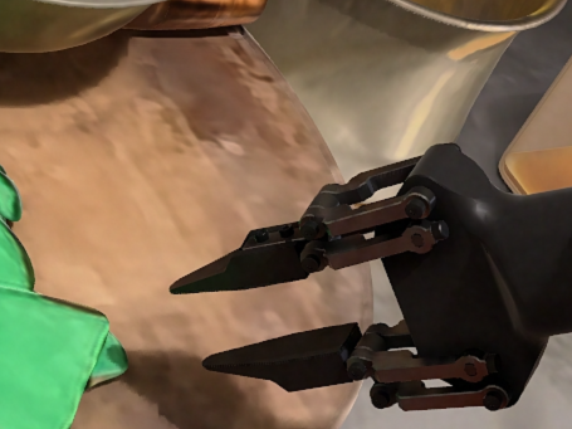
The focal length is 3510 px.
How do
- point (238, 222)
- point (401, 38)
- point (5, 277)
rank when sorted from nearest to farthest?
point (5, 277) < point (238, 222) < point (401, 38)

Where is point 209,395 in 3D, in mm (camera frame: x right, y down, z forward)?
(-29, 68, 1319)

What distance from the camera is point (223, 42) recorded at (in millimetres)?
1497

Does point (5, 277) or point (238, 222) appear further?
point (238, 222)

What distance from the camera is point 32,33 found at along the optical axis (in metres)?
1.342

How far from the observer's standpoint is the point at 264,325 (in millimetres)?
1369

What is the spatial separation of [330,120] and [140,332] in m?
0.285

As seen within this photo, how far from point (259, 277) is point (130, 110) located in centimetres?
20.9

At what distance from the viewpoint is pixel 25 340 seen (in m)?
1.272

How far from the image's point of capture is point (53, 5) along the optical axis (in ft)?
4.341

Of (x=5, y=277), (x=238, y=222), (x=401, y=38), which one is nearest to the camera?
(x=5, y=277)

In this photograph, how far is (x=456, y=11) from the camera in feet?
5.595

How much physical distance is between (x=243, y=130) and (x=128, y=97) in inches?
2.16

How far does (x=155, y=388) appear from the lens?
4.282 ft

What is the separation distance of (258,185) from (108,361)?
166 millimetres

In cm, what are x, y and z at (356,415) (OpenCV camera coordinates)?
(3.0, 8.6, 151.0)

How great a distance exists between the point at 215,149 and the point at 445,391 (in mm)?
248

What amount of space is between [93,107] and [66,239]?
0.294 feet

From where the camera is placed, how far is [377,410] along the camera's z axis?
152.0 cm

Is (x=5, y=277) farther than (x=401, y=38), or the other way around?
(x=401, y=38)

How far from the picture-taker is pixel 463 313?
1.209 metres

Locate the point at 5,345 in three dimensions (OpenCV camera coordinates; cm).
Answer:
(-10.1, 4.7, 126.4)
